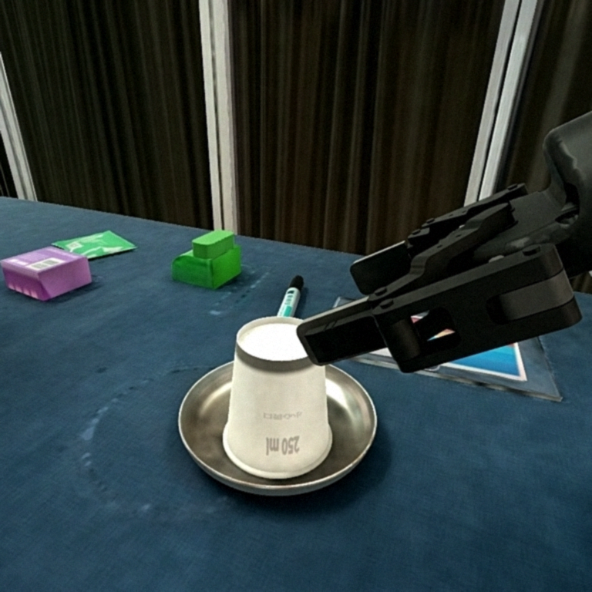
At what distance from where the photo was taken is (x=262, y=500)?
253mm

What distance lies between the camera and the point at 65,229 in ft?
2.357

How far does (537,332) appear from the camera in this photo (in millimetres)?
132

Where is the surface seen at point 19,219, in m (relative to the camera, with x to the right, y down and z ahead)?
(-0.491, -0.136, 0.762)

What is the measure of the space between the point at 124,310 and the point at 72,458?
21.1cm

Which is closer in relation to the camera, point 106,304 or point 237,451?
point 237,451

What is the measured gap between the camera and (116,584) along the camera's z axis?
0.207m

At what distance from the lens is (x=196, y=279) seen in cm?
52.4

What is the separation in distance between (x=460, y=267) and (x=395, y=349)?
0.050 meters

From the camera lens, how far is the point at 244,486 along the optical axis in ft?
0.794

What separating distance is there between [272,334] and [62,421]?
6.62 inches

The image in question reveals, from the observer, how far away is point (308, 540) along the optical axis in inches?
9.11

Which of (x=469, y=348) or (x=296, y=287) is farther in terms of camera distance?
(x=296, y=287)

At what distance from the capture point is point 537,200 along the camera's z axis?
0.189 meters

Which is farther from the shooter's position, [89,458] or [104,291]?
[104,291]

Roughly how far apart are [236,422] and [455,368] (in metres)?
0.211

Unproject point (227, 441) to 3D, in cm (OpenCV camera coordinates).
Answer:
(-4.5, 9.6, 28.4)
